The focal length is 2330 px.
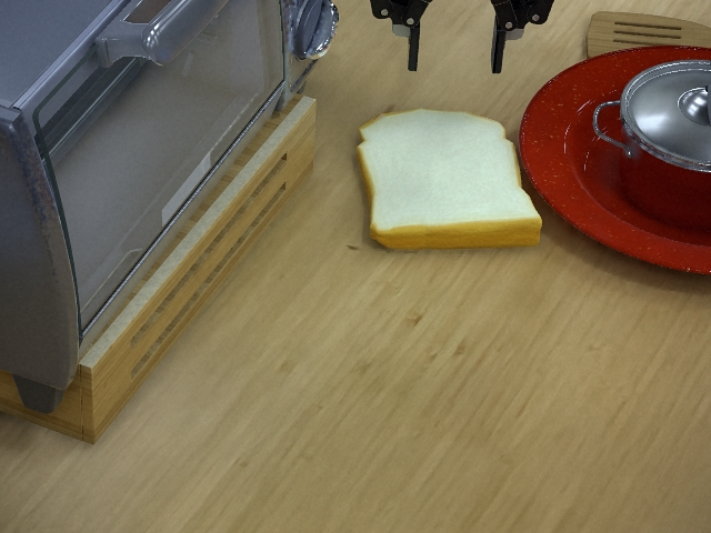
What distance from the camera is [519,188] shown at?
1.564 m

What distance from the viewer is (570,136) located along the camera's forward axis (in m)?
1.617

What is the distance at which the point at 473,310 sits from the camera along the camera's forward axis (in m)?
1.500

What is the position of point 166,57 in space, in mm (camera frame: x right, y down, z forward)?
(-104, -115, 1273)

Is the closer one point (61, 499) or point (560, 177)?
point (61, 499)

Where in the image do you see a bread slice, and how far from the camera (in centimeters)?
[423, 173], 158.0 centimeters

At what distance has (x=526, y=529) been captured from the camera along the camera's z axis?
1351 millimetres

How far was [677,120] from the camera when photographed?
1557mm

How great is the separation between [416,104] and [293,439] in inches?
14.14

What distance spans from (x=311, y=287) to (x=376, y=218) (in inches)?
2.71

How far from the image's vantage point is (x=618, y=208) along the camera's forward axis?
1586 mm

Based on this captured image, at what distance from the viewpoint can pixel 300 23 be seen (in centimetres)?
151.6

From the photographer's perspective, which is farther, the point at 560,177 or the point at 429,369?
the point at 560,177

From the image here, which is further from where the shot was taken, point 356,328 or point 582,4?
point 582,4

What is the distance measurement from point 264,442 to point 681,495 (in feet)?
0.820

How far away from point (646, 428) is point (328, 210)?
282 mm

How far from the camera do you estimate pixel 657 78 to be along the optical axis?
160.8cm

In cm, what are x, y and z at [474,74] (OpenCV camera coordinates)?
(8.7, -14.0, 170.4)
